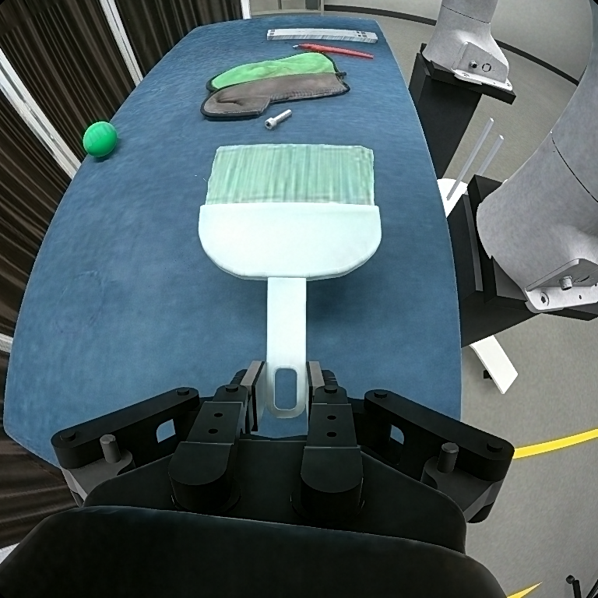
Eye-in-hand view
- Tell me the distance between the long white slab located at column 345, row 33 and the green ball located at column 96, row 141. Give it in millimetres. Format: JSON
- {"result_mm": 615}
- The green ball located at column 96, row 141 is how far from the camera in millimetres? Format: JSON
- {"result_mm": 339}
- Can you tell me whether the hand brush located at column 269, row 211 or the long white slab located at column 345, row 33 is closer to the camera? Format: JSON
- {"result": "hand brush"}
